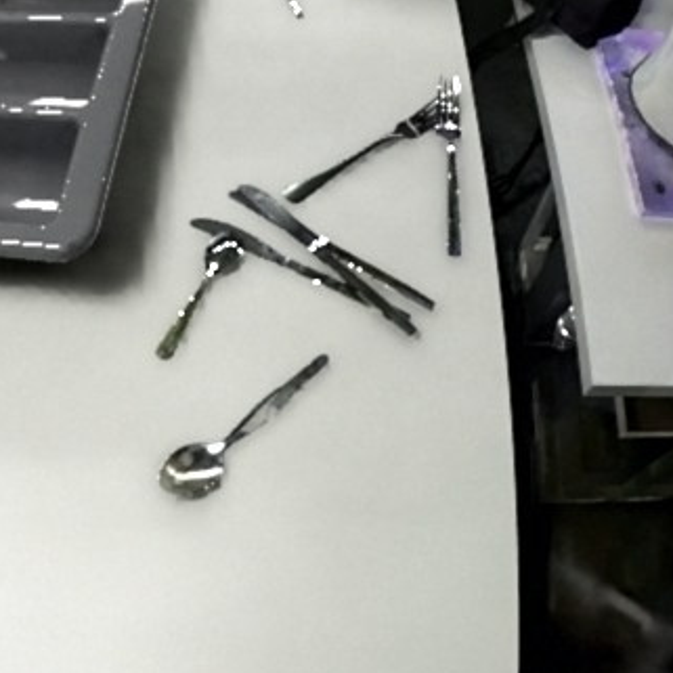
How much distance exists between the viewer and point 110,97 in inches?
24.67

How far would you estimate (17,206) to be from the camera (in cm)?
67.7

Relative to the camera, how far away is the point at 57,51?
2.295 ft

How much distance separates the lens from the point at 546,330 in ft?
3.773

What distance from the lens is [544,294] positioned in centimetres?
110.9

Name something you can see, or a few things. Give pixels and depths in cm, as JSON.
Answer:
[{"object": "spoon", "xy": [191, 470], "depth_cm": 59.3}]

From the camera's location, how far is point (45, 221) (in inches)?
26.64

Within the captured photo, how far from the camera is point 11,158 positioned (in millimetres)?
658

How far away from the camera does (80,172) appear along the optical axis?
1.932 feet
